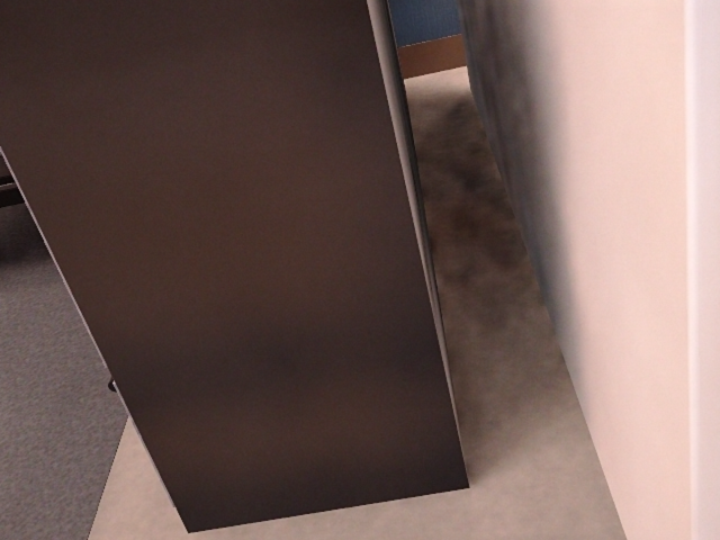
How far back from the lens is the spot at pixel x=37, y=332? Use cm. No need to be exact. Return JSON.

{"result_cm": 116}

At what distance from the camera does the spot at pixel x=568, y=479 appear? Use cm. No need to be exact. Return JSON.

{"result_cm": 74}

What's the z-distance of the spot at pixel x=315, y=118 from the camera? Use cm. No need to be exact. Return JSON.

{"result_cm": 57}

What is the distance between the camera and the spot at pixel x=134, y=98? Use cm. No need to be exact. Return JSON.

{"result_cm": 56}

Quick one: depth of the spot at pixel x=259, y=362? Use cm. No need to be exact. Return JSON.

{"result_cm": 68}

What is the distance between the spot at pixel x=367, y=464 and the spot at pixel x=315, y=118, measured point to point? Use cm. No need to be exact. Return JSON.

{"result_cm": 33}

